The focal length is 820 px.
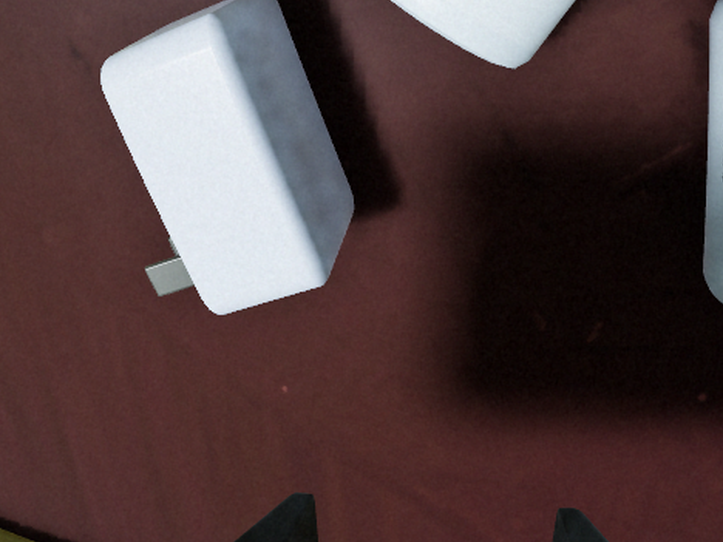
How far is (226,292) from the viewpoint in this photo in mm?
135

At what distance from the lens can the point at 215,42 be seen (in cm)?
11.6

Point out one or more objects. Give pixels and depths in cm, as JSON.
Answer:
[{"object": "white charger", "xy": [255, 111], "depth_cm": 12.2}]

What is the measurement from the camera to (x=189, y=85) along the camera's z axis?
119mm

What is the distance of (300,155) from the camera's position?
135mm

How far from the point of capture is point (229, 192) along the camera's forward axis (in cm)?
12.7

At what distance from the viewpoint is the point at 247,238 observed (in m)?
0.130
